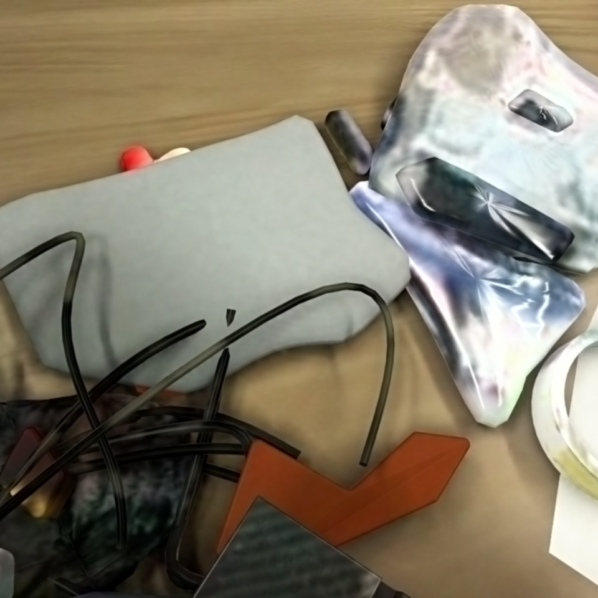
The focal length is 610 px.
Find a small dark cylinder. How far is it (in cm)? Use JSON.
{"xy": [351, 144], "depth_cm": 36.0}
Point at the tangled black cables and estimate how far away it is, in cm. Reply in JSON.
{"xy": [10, 556], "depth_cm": 23.7}
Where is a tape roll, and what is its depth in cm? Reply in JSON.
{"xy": [567, 455], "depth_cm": 30.1}
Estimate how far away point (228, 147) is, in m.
0.345
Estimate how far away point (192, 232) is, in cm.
31.5
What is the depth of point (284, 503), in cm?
26.2
